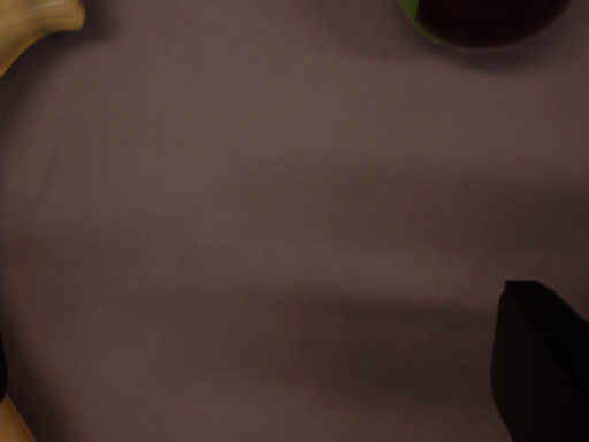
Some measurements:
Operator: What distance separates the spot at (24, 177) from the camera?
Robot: Approximately 228 mm.
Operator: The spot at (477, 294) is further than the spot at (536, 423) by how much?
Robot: I'd say 149 mm.
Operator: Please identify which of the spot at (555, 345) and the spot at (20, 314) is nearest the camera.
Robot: It's the spot at (555, 345).
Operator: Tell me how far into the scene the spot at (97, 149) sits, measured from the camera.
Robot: Maybe 227 mm.
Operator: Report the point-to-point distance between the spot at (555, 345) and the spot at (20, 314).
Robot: Roughly 202 mm.
